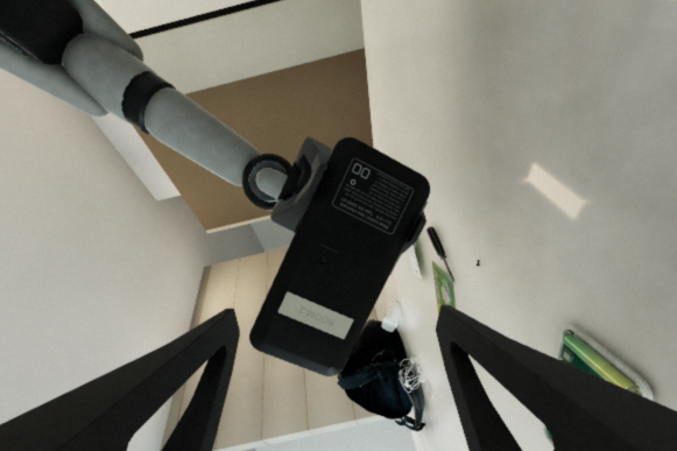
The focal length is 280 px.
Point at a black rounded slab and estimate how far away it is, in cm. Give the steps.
Pixel: (343, 225)
Opposite edges: (286, 361), (389, 156)
Span in pixels = sqrt((389 - 286)^2 + (361 - 156)^2) = 229 px
Real span ≈ 12.6 cm
Distance from the camera = focal length * real span / span in pixels = 280 * 12.6 / 229 = 15.4 cm
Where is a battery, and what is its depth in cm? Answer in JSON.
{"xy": [596, 359], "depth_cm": 16.6}
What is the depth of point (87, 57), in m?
0.289
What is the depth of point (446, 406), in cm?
59.7
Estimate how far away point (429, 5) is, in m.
0.279
